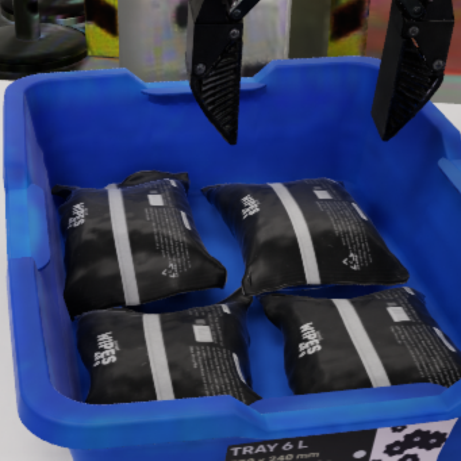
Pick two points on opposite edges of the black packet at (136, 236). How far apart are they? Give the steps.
Real size ≈ 7.0 cm
Edges: (65, 252), (194, 224)
Size in pixels = √((194 − 65)² + (252 − 224)²) = 132 px
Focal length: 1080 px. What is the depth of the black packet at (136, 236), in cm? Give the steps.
Distance from the camera = focal length × real size ÷ size in pixels = 1080 × 7.0 ÷ 132 = 57.3 cm
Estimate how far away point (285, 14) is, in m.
2.438
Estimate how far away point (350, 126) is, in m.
0.669
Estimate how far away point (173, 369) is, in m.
0.464
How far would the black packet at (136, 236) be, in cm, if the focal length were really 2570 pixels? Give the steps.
Distance from the camera = focal length × real size ÷ size in pixels = 2570 × 7.0 ÷ 132 = 136.3 cm
